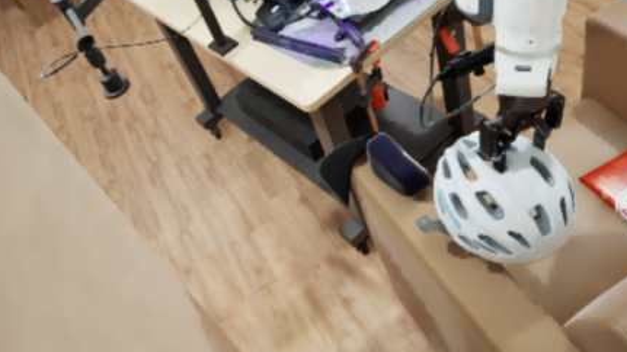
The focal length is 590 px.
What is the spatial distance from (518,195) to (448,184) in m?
0.115

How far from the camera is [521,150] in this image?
96.2 cm

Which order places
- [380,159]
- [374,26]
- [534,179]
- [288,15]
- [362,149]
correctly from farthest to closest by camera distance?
[288,15], [374,26], [362,149], [380,159], [534,179]

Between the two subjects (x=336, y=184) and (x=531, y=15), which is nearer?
(x=531, y=15)

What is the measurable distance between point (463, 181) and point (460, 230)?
81 mm

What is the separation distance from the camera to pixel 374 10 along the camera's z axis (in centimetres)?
148.4

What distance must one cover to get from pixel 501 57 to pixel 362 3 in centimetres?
70.6

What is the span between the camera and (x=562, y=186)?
932mm

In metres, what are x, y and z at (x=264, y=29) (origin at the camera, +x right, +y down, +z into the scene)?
(-0.136, -0.402, 1.621)

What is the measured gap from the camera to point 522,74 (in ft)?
2.623

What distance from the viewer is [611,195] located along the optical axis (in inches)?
51.01

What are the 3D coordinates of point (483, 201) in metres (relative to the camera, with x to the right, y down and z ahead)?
(0.269, 0.040, 0.948)

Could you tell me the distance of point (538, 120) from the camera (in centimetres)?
91.3

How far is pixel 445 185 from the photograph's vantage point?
0.993m

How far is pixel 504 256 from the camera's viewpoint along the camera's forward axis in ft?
3.116

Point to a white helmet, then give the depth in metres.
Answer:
(534, 176), 0.923 metres

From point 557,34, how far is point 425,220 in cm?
38.7

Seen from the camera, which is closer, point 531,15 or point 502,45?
point 531,15

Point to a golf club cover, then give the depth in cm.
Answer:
(380, 147), 117.6 cm
